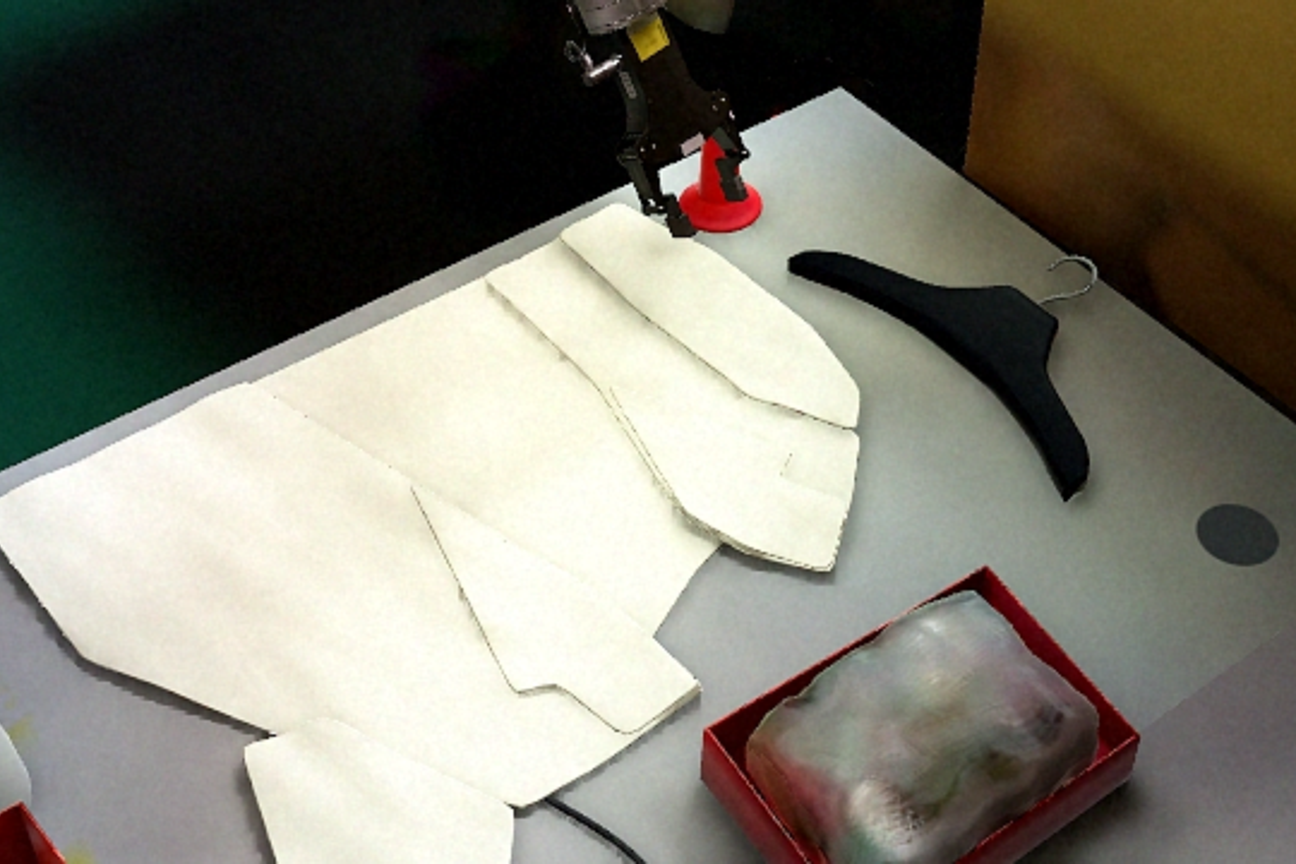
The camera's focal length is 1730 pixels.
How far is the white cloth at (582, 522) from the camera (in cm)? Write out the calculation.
Actual size ≈ 48.3 cm
Endpoints: (199, 705), (858, 392)
Size in pixels = √((858 - 199)² + (705 - 392)²) = 730 px
Distance from the camera = focal length × actual size / size in pixels = 1730 × 48.3 / 730 = 114.5 cm
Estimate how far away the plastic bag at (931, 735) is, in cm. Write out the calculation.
Actual size ≈ 17.2 cm
Endpoints: (792, 833), (1039, 660)
Size in pixels = √((1039 - 792)² + (833 - 660)²) = 302 px
Distance from the camera = focal length × actual size / size in pixels = 1730 × 17.2 / 302 = 98.5 cm
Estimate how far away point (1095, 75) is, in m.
1.267
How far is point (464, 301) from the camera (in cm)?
130.2
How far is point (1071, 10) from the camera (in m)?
1.257
